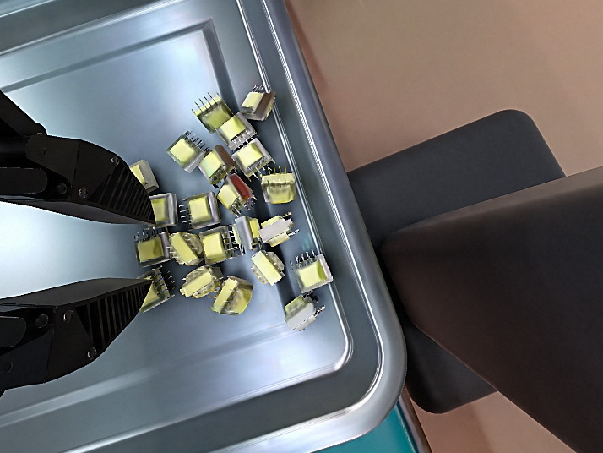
**Question:** Is it the point at (431, 20) or the yellow transformer at (181, 147) that's closer to the camera?
**Answer:** When the point at (431, 20) and the yellow transformer at (181, 147) are compared by distance to the camera, the closer is the yellow transformer at (181, 147).

**Question:** Measure the point at (135, 6) to the yellow transformer at (181, 147), straight line. Give it in centimeters.
**Answer:** The actual distance between the point at (135, 6) and the yellow transformer at (181, 147) is close to 11.2 cm.

**Question:** Estimate the camera's range to the point at (135, 6). Give it in centimeters.
**Answer:** The z-distance from the camera to the point at (135, 6) is 20.2 cm.

**Question:** Can you tell how far the point at (334, 327) is from the camera, in centimeters?
**Answer:** Looking through the camera, the point at (334, 327) is about 18.9 cm away.

**Question:** Work out how far the point at (216, 430) is from the camera's viewpoint. Give it in centimeters.
**Answer:** In camera coordinates, the point at (216, 430) has a depth of 17.9 cm.

**Question:** Quick sanity check: the point at (121, 240) more than 13 cm out from the camera?
**Answer:** yes

**Question:** What's the distance to the point at (68, 8) from the camera position, in centimeters?
**Answer:** Seen from the camera, the point at (68, 8) lies at a depth of 19.5 cm.

**Question:** What depth would a depth sensor at the camera report for the point at (188, 271), in centimeters?
**Answer:** The estimated depth of the point at (188, 271) from the camera is 19.3 cm.

